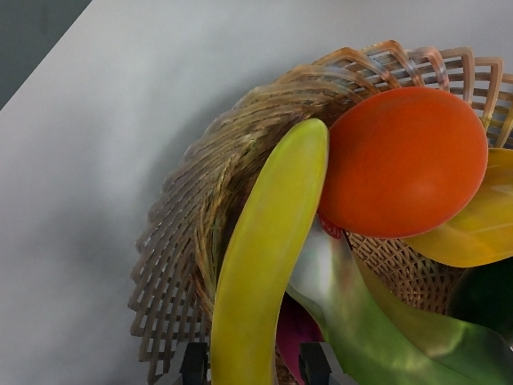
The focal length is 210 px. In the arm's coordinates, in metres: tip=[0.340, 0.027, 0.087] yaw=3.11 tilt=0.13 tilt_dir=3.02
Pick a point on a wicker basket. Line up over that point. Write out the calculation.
Wicker basket: at (242, 128)
Where the gripper would land: (247, 321)
Offset right in the picture ≈ -0.005 m
Offset up in the picture ≈ 0.114 m
Picture right, in the arm's axes = (cos(yaw), sin(yaw)) = (cos(3.11), sin(3.11)) = (-1.000, 0.032)
Picture up, in the arm's axes = (-sin(yaw), cos(yaw)) = (-0.032, -1.000)
Move = offset right * picture right + offset up * picture up = -0.005 * (-1.000, 0.032) + 0.114 * (-0.032, -1.000) = (0.001, -0.114) m
New position = tip + move = (0.340, 0.027) + (0.001, -0.114) = (0.341, -0.087) m
Distance to move = sqrt(0.001^2 + (-0.114)^2) = 0.114 m
Lined up to begin with (within 0.02 m)? 0.114 >= 0.02, so no
